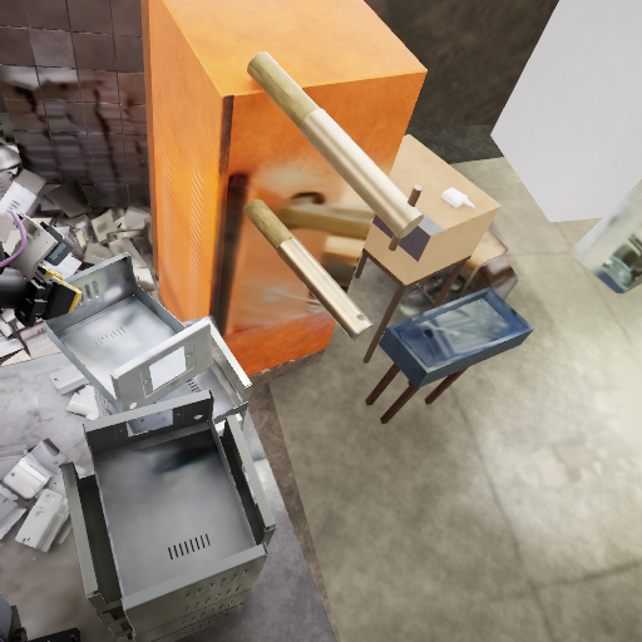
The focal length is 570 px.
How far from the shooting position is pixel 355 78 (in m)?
1.174

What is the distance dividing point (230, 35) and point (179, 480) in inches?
35.51

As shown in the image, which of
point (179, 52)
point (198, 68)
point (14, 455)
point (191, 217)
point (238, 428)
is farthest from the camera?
point (191, 217)

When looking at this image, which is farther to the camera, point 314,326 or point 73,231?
point 73,231

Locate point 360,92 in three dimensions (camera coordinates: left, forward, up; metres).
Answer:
(-0.083, 1.206, 0.481)

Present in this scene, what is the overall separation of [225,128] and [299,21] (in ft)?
1.146

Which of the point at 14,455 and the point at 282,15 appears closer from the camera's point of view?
the point at 14,455

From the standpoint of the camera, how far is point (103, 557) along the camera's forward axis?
0.699 m

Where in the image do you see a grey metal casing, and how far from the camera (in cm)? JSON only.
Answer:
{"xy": [169, 345], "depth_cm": 77.9}

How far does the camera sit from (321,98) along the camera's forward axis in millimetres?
1169

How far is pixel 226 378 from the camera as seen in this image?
3.425 ft

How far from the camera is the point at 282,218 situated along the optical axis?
1413mm

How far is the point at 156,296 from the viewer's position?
2117 mm

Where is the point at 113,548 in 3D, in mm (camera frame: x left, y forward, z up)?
(244, 674, -267)

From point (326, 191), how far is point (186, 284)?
0.564m

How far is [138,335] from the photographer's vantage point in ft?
2.986

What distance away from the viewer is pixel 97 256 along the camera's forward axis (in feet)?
7.103

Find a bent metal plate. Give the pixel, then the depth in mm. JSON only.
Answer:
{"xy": [47, 523], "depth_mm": 955}

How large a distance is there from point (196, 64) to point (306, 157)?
0.297m

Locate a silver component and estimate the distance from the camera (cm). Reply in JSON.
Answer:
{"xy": [26, 477], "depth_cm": 98.8}
